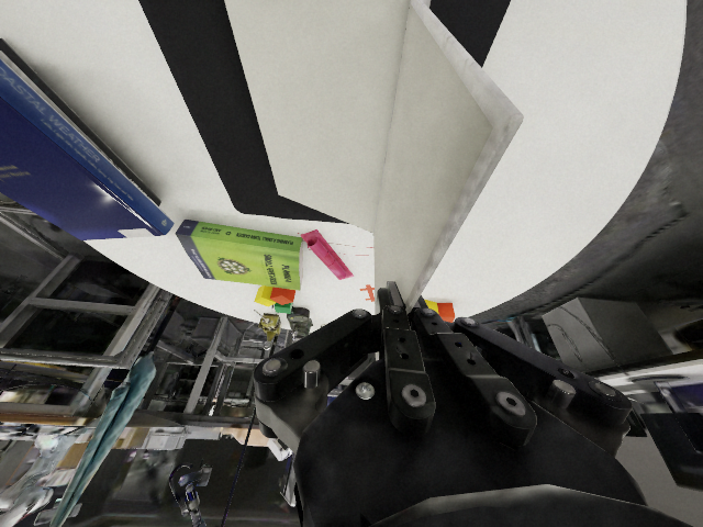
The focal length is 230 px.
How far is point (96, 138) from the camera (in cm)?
35.0
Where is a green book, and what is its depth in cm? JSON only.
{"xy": [229, 248], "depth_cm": 50.4}
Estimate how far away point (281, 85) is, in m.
0.243
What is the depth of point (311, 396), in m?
0.076
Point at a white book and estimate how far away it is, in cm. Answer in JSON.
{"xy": [378, 112], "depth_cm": 21.7}
